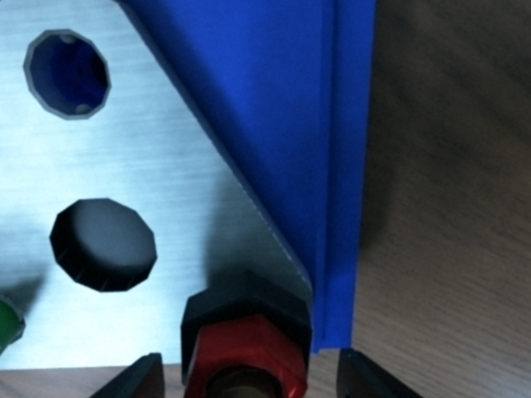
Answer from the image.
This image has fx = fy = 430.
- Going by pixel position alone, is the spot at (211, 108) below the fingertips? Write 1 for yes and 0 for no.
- 0
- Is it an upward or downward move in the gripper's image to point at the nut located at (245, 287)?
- up
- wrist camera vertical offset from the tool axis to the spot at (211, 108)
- up: 66 millimeters
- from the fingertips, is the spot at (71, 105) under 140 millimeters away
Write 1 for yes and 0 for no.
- 1
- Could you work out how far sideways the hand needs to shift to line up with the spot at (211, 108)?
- left: 12 millimeters
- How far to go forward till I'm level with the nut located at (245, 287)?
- 9 millimeters
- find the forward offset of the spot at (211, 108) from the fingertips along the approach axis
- 44 millimeters
